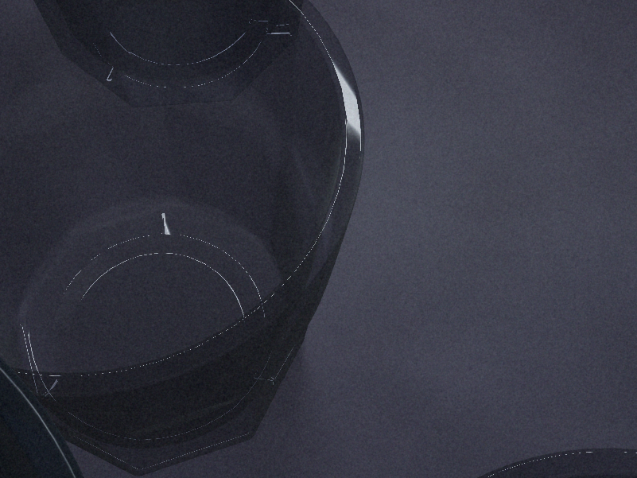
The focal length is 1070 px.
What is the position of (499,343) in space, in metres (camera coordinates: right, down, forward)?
(0.042, 0.024, 0.246)

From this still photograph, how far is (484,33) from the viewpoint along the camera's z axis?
0.929ft

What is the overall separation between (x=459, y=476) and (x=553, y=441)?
0.023 metres

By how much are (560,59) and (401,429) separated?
0.109 meters

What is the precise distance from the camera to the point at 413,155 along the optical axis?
26.7 cm

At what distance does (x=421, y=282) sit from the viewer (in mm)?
252

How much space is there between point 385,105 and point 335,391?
0.077 metres

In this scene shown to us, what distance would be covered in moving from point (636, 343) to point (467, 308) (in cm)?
3.9

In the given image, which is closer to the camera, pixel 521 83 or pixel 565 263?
pixel 565 263

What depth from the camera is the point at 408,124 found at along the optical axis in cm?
27.1

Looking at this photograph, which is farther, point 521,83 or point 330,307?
point 521,83

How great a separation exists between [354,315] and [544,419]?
0.159 feet

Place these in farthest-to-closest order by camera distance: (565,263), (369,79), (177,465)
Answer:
(369,79) > (565,263) > (177,465)

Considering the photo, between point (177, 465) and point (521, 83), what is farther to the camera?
point (521, 83)

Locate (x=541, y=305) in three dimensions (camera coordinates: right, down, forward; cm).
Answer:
(5.2, 1.6, 25.0)

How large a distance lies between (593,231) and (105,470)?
0.127 metres

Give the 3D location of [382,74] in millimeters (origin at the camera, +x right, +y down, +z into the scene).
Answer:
(17, -43, 277)

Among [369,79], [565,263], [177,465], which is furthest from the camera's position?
[369,79]

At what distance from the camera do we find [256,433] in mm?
236

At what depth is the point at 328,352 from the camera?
0.244m

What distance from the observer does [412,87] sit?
27.5 cm

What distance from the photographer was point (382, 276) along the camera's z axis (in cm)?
25.3

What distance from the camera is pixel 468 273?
253 millimetres
